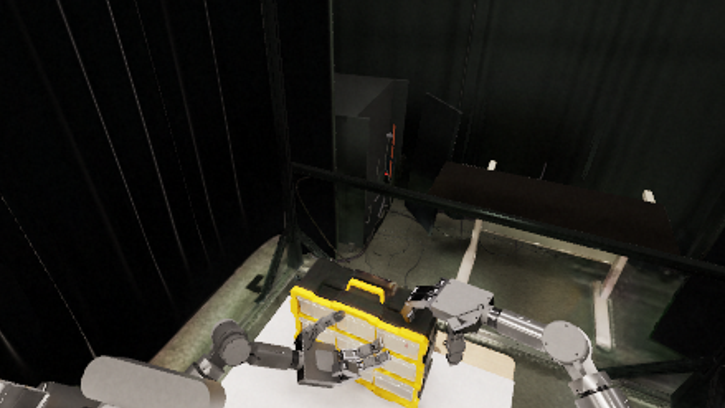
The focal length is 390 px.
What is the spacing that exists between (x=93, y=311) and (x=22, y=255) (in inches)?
15.25

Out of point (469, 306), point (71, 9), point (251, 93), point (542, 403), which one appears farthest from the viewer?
point (251, 93)

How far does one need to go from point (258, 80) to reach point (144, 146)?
81.5 centimetres

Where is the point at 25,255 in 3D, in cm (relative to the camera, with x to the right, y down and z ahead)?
(-142.1, 21.3, 154.3)

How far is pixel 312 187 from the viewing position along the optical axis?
2.498 meters

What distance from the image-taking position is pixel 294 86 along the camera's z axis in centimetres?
213.5

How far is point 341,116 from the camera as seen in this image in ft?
7.444

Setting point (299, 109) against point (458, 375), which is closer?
point (458, 375)

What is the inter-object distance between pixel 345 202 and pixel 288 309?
4.146 ft

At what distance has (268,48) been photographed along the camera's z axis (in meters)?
1.739

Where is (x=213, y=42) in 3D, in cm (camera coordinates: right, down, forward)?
(-81.8, -88.7, 202.6)

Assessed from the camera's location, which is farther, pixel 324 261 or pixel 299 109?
pixel 299 109

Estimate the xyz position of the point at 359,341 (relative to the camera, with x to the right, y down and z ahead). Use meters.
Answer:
(-0.015, 0.371, 1.076)

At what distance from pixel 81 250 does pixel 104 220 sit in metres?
0.150

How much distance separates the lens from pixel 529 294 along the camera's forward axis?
253.7 centimetres

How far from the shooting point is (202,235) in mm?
2310

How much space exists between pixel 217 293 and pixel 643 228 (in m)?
2.342

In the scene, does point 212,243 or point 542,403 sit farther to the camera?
point 212,243

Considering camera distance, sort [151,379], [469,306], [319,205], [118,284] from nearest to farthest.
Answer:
[151,379]
[469,306]
[118,284]
[319,205]

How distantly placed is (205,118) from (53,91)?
80.0 centimetres

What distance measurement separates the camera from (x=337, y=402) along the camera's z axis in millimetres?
1145

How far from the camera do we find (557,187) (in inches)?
85.13

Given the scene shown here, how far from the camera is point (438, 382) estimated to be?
120.8 centimetres
